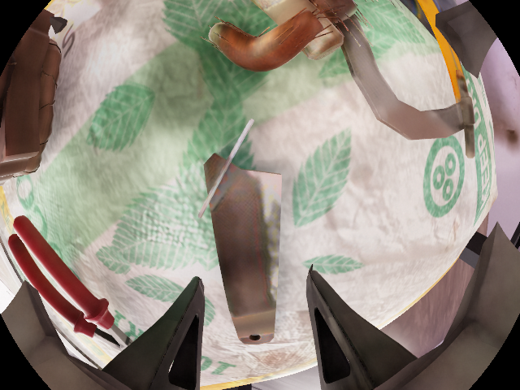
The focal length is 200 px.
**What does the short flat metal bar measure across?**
Close to 0.034 m.

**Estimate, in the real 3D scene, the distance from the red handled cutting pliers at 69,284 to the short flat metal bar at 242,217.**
About 0.147 m, straight-line.

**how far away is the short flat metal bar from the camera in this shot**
Its depth is about 0.097 m.

